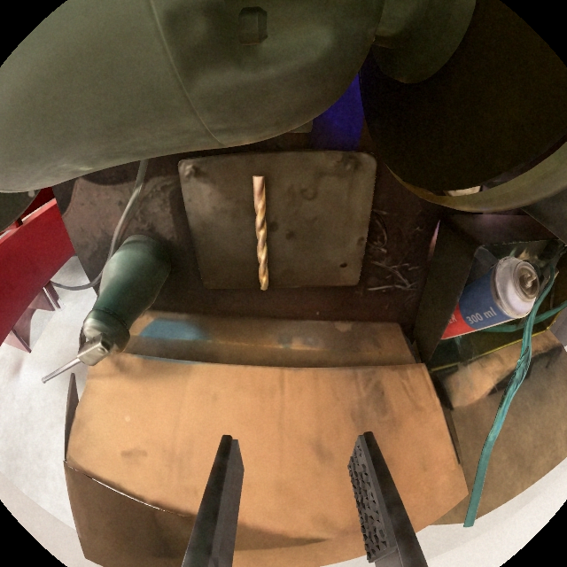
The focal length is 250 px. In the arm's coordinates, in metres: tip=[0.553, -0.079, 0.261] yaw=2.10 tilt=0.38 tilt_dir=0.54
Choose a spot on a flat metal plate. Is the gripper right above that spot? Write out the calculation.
Flat metal plate: pixel (316, 250)
Where the gripper would land: (288, 233)
Gap right in the picture ≈ 0.030 m
Gap up in the picture ≈ -0.020 m
Picture right, in the arm's axes = (cos(yaw), sin(yaw)) = (cos(2.10), sin(2.10)) = (-0.505, 0.863)
Picture up, in the arm's axes = (-sin(yaw), cos(yaw)) = (-0.863, -0.505)
Move = gap right × picture right + gap up × picture up = 0.030 × (-0.505, 0.863) + (-0.020) × (-0.863, -0.505) = (0.002, 0.036) m
Target = tip + move = (0.553, -0.079) + (0.002, 0.036) = (0.555, -0.043) m
Distance to move = √(0.002² + 0.036²) = 0.036 m
Lined up (within 0.02 m)? 0.036 ≥ 0.02, so no
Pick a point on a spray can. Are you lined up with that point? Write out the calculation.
Spray can: pixel (515, 283)
Where the gripper would land: (288, 233)
Gap right in the picture ≈ 0.174 m
Gap up in the picture ≈ 0.027 m (measured parallel to the ground, though from here the point appears below the landing spot)
Picture right, in the arm's axes = (cos(yaw), sin(yaw)) = (cos(2.10), sin(2.10)) = (-0.505, 0.863)
Picture up, in the arm's axes = (-sin(yaw), cos(yaw)) = (-0.863, -0.505)
Move = gap right × picture right + gap up × picture up = 0.174 × (-0.505, 0.863) + 0.027 × (-0.863, -0.505) = (-0.111, 0.137) m
Target = tip + move = (0.553, -0.079) + (-0.111, 0.137) = (0.442, 0.058) m
Distance to move = √((-0.111)² + 0.137²) = 0.176 m
Lined up (within 0.02 m)? 0.176 ≥ 0.02, so no
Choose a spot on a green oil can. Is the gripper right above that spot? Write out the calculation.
Green oil can: pixel (137, 260)
Where the gripper would land: (288, 233)
Gap right in the picture ≈ -0.153 m
Gap up in the picture ≈ -0.008 m
Picture right, in the arm's axes = (cos(yaw), sin(yaw)) = (cos(2.10), sin(2.10)) = (-0.505, 0.863)
Picture up, in the arm's axes = (-sin(yaw), cos(yaw)) = (-0.863, -0.505)
Move = gap right × picture right + gap up × picture up = -0.153 × (-0.505, 0.863) + (-0.008) × (-0.863, -0.505) = (0.084, -0.128) m
Target = tip + move = (0.553, -0.079) + (0.084, -0.128) = (0.637, -0.207) m
Distance to move = √(0.084² + (-0.128)²) = 0.153 m
Lined up (within 0.02 m)? 0.153 ≥ 0.02, so no
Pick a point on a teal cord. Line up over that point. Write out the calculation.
Teal cord: pixel (479, 479)
Where the gripper would land: (288, 233)
Gap right in the picture ≈ 0.201 m
Gap up in the picture ≈ -0.142 m
Picture right, in the arm's axes = (cos(yaw), sin(yaw)) = (cos(2.10), sin(2.10)) = (-0.505, 0.863)
Picture up, in the arm's axes = (-sin(yaw), cos(yaw)) = (-0.863, -0.505)
Move = gap right × picture right + gap up × picture up = 0.201 × (-0.505, 0.863) + (-0.142) × (-0.863, -0.505) = (0.021, 0.245) m
Target = tip + move = (0.553, -0.079) + (0.021, 0.245) = (0.574, 0.166) m
Distance to move = √(0.021² + 0.245²) = 0.246 m
Lined up before the move (within 0.02 m)? 0.246 ≥ 0.02, so no
